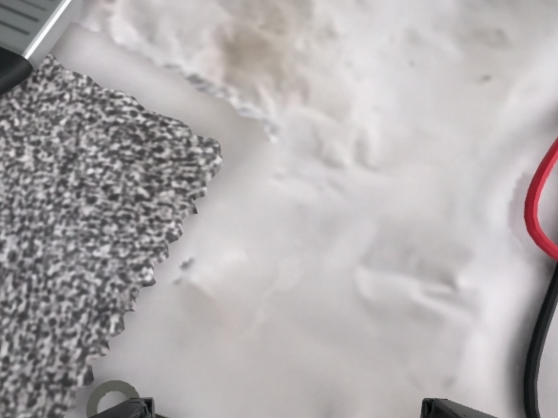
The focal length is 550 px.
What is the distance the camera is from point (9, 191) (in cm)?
14.6

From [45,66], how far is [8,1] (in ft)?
0.069

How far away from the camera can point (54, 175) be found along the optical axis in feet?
0.485

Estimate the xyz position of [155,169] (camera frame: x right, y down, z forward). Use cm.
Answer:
(-3.4, -1.1, 15.0)

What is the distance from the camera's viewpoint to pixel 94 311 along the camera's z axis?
136 mm

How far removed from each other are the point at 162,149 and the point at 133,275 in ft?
0.120

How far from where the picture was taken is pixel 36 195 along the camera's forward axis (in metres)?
0.146

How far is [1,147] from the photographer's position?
0.150m

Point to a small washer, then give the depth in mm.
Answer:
[109, 386], 132 mm

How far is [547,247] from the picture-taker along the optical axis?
5.69 inches

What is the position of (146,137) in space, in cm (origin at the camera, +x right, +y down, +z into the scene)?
(-3.8, -2.0, 15.3)

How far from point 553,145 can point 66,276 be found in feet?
0.444

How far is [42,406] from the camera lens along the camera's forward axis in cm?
12.8

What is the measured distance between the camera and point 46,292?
0.137 m
